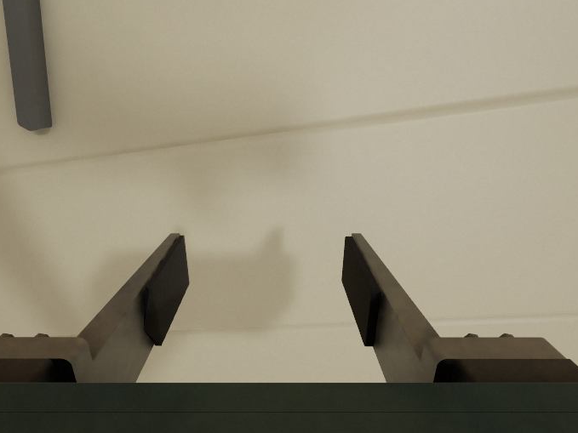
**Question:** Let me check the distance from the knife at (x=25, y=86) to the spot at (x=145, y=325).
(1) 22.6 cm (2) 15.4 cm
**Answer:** 1

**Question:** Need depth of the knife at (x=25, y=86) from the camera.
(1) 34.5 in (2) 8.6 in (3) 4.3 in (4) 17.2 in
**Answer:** 2

